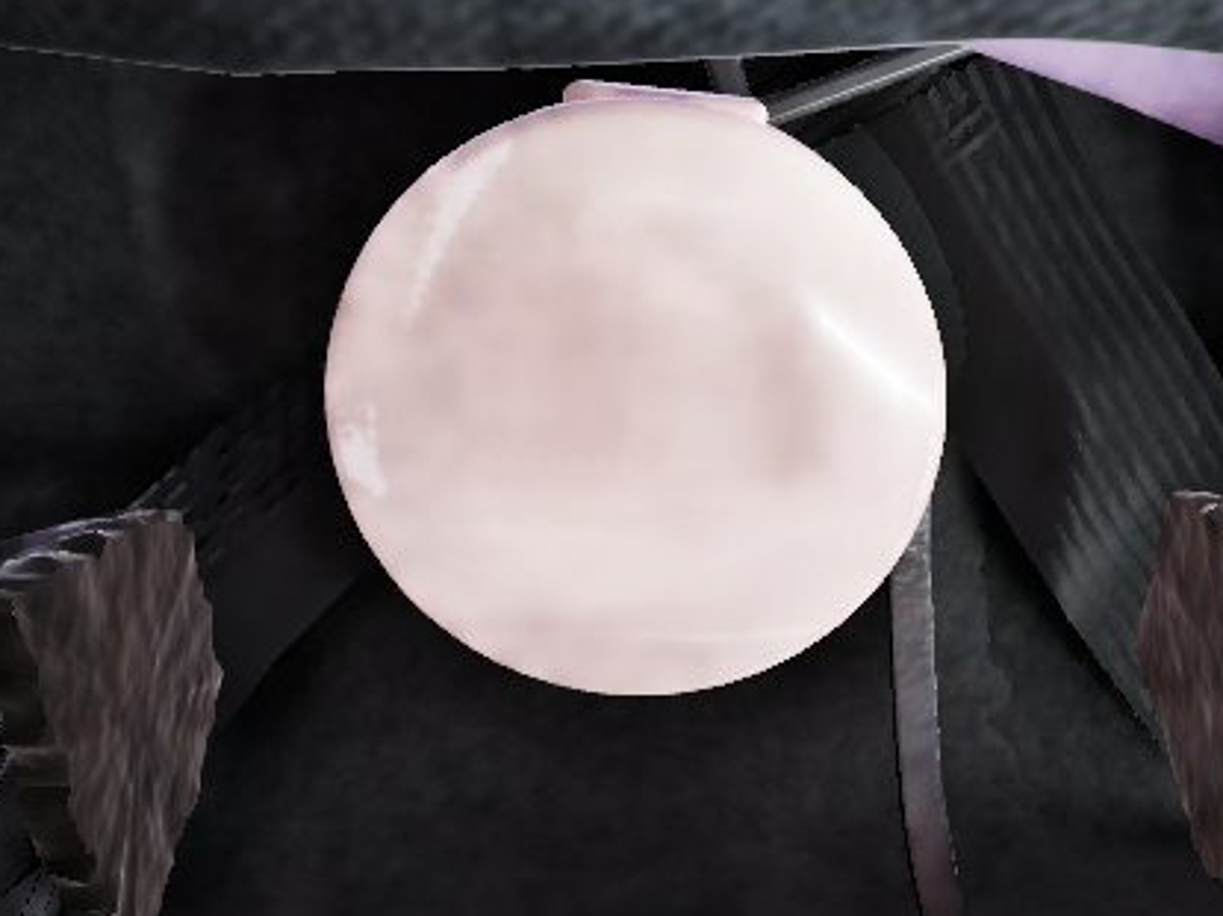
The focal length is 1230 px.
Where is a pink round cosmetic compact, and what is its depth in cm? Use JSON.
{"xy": [688, 381], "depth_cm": 11.2}
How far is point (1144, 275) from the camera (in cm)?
12.2
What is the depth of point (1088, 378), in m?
0.12
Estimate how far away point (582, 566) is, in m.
0.12
